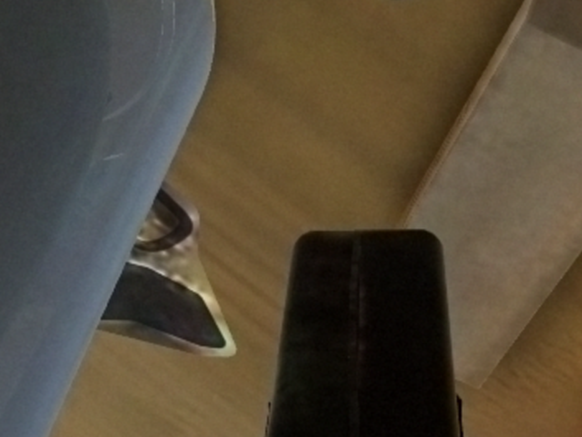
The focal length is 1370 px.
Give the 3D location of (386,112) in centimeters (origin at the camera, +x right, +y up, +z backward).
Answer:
(1.5, 1.7, -22.0)

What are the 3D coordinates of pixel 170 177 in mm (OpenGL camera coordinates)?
(-21, 7, -247)

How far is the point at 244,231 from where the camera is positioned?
25.1 centimetres

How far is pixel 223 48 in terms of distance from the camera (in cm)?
22.2

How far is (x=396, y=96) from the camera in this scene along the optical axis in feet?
0.710

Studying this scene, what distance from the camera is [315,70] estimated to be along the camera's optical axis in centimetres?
21.8

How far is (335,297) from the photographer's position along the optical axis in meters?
0.100

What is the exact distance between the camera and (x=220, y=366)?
281 millimetres

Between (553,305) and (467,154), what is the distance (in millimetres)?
49

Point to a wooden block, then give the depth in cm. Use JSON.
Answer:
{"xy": [503, 233], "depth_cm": 20.9}

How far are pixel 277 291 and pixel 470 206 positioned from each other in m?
0.062

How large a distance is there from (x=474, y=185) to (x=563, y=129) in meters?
0.019

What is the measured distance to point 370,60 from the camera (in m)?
0.213

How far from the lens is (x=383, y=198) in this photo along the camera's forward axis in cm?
23.3

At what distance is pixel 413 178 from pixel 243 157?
0.030 m
